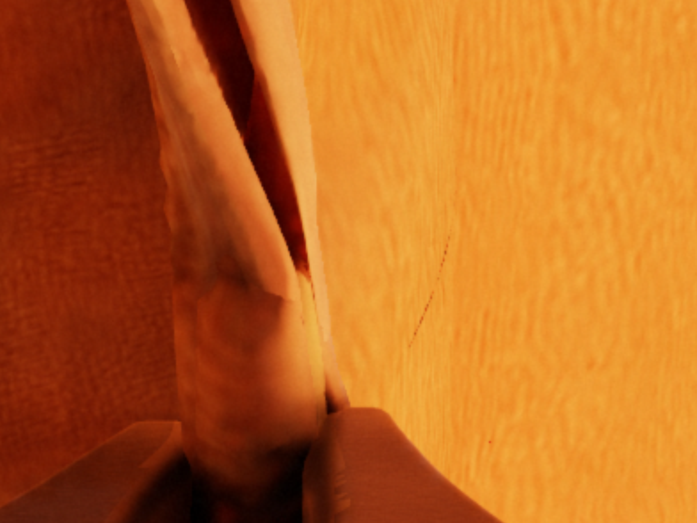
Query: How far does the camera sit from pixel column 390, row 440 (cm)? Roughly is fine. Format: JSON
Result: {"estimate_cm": 13}
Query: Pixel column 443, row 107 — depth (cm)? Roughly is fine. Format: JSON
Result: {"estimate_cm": 17}
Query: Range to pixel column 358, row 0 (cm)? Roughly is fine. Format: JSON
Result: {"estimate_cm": 15}
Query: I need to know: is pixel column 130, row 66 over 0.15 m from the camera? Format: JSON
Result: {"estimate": true}
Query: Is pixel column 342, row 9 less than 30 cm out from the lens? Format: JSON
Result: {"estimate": true}
